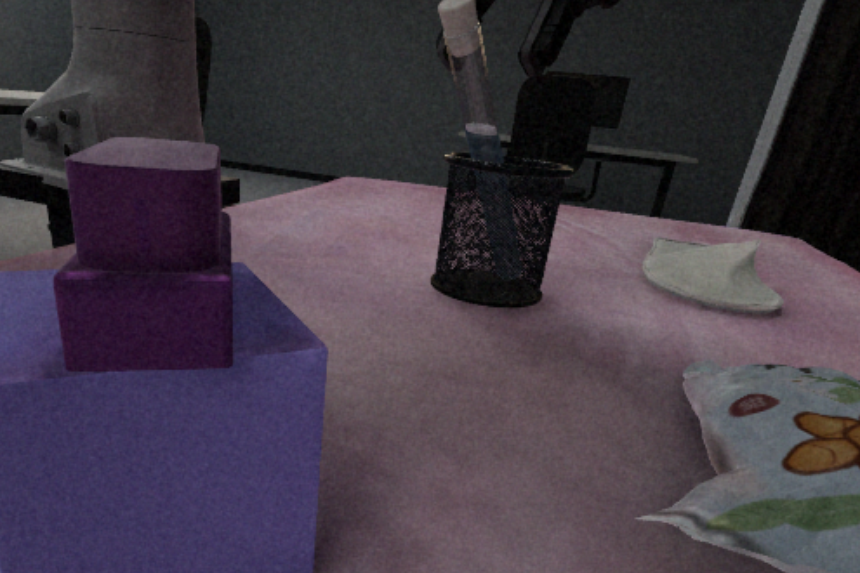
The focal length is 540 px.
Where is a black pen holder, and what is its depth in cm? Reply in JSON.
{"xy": [463, 292], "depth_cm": 39.6}
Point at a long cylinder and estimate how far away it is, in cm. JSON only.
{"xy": [463, 49], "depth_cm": 30.0}
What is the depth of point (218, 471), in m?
0.121
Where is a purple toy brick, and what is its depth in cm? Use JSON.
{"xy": [143, 282], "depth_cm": 9.6}
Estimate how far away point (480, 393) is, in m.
0.262
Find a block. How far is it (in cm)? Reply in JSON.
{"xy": [73, 504], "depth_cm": 10.9}
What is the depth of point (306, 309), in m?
0.342
